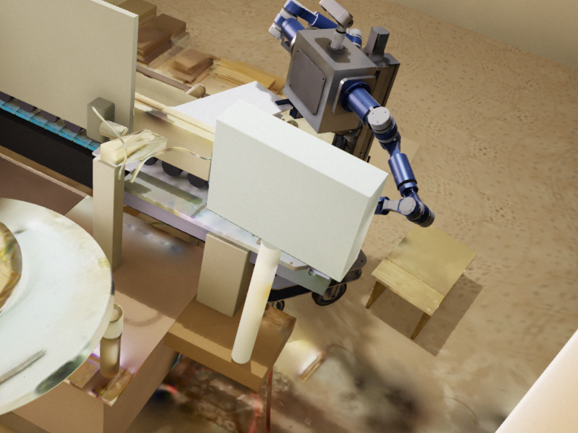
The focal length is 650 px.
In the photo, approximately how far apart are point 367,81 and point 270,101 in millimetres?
645

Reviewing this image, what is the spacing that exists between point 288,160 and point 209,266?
0.714m

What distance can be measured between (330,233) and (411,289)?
1469 millimetres

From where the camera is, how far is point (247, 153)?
5.388 ft

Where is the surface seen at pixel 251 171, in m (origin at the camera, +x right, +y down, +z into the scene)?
(-0.096, -0.116, 1.672)

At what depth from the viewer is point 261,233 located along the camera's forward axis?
1799 mm

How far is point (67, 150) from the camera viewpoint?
2.327 meters

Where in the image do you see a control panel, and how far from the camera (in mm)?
(321,186), 1577 mm

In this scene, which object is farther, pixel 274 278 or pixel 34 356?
pixel 274 278

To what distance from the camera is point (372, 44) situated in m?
2.380

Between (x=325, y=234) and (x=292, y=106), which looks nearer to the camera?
(x=325, y=234)

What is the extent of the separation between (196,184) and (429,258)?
1456 mm

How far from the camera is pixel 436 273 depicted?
10.280 feet

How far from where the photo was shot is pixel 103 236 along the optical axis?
7.246 feet

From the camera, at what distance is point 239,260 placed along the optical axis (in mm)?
2097

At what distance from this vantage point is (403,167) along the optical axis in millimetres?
2104

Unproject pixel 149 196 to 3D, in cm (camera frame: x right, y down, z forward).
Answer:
(-46.2, -6.5, 213.3)

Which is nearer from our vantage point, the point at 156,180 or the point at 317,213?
the point at 317,213
